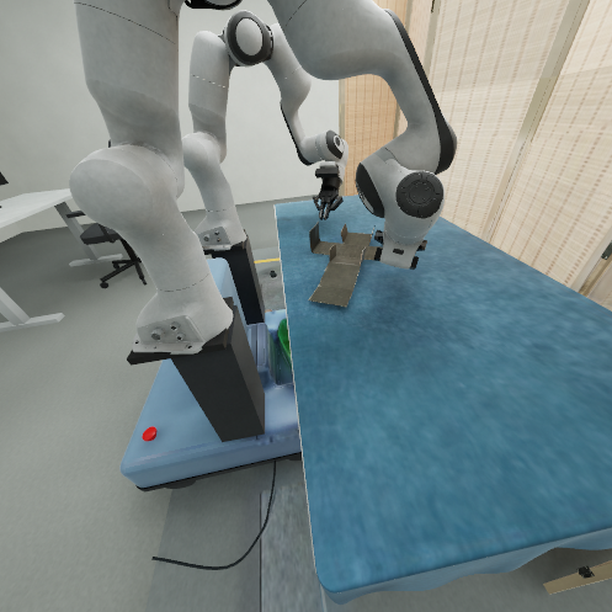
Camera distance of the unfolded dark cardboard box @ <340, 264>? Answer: Approx. 74.2 cm.
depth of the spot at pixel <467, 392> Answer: Approx. 43.4 cm.
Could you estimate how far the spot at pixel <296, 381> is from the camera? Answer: Approx. 47.7 cm.
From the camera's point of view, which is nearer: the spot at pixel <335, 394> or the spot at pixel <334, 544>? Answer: The spot at pixel <334, 544>.
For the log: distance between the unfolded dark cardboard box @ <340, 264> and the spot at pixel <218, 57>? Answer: Approx. 67.0 cm.
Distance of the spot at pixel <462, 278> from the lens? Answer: Approx. 67.3 cm.
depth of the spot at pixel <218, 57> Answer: Approx. 57.6 cm.
